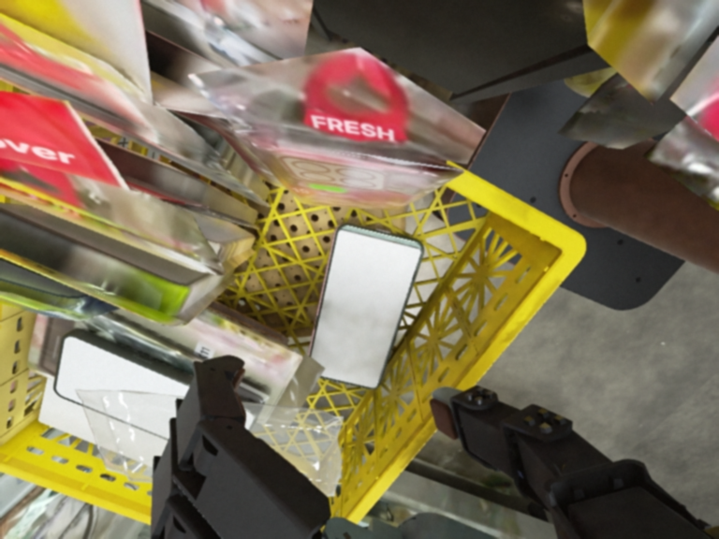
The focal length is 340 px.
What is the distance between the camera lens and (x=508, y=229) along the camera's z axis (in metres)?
0.266

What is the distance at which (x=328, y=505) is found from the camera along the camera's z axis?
0.330 feet

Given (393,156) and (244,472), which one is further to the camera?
(393,156)

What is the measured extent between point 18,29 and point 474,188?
18.6 cm

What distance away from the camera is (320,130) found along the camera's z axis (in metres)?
0.129

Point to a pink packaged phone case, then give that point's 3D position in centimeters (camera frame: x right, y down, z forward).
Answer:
(360,157), at (0.1, -4.4, 13.4)

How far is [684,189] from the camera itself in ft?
1.412

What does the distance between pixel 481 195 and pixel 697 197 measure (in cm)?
40.7

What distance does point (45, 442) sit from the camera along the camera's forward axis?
1.103 ft

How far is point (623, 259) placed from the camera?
29.54 inches

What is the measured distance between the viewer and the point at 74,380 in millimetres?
288

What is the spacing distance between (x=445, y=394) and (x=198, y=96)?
18.8 cm

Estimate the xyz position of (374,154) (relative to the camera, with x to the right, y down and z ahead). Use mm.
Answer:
(6, -45, 133)

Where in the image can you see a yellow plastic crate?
(551, 267)

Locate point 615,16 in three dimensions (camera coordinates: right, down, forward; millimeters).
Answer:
(74, -73, 99)

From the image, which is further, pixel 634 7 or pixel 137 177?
pixel 137 177

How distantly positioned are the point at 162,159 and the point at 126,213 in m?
0.191

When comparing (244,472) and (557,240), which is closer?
(244,472)

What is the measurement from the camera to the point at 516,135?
26.29 inches

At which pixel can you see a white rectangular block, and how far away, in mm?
(356, 306), 328 mm
